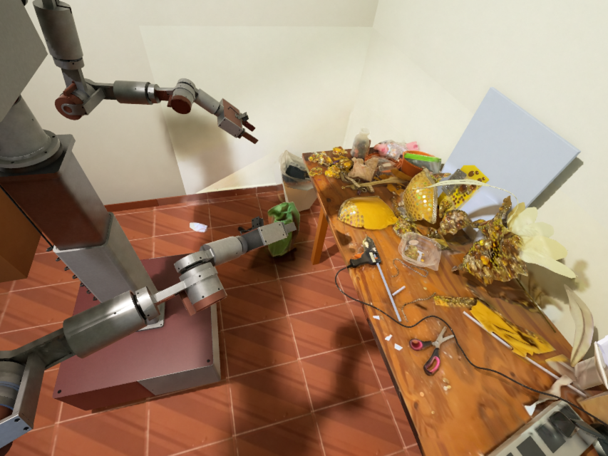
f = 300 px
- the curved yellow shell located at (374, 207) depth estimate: 111 cm
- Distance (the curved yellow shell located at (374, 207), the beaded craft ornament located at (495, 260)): 41 cm
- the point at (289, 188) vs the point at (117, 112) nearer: the point at (117, 112)
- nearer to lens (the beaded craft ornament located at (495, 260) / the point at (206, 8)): the beaded craft ornament located at (495, 260)
